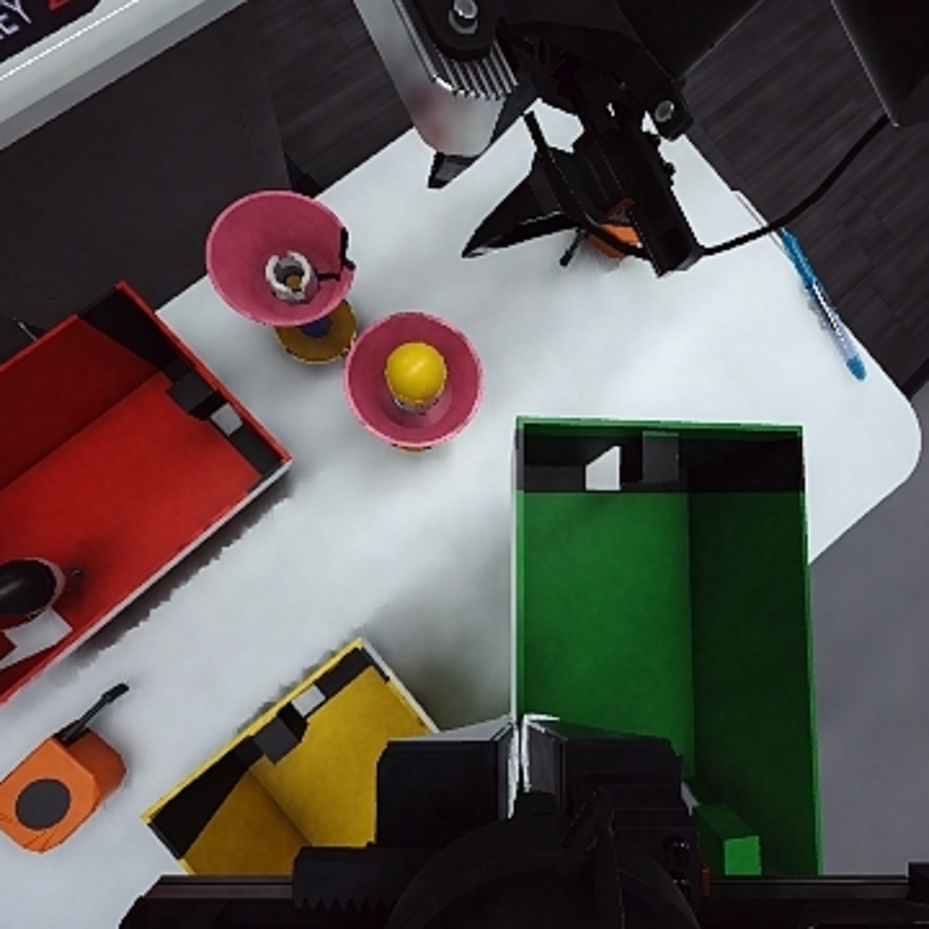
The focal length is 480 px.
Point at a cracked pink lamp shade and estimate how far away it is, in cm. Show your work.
Location: (326, 238)
Edges: (281, 190), (281, 324)
Size in pixels = 324 - 190 = 134 px
Physical size ≈ 6.5 cm
Depth = focal length · physical size / size in pixels = 480 · 6.5 / 134 = 23.3 cm
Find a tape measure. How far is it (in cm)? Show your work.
Location: (45, 790)
Edges: (46, 741), (103, 802)
Size in pixels = √((103 - 46)² + (802 - 741)²) = 83 px
Physical size ≈ 4.5 cm
Depth = focal length · physical size / size in pixels = 480 · 4.5 / 83 = 26.0 cm
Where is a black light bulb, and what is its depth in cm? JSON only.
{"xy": [37, 576], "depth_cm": 24.5}
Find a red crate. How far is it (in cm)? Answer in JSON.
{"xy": [109, 393], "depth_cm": 29.1}
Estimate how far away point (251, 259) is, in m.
0.257
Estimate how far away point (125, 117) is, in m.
0.415
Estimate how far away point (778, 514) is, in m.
0.212
